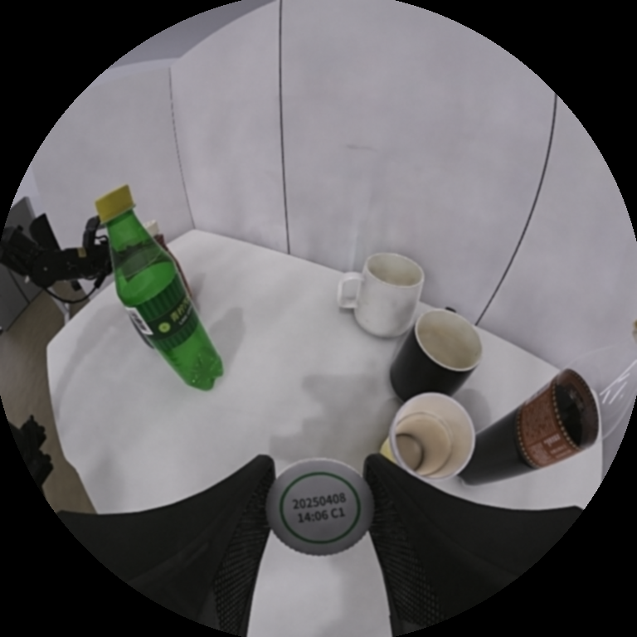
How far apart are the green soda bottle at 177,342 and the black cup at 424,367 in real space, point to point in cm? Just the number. 23
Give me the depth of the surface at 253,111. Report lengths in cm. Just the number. 28
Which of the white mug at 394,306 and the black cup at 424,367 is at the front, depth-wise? black cup
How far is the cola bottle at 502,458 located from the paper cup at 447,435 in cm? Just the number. 6
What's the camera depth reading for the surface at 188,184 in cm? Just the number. 50
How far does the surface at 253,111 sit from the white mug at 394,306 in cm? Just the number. 43
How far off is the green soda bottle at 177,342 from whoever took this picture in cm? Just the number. 18
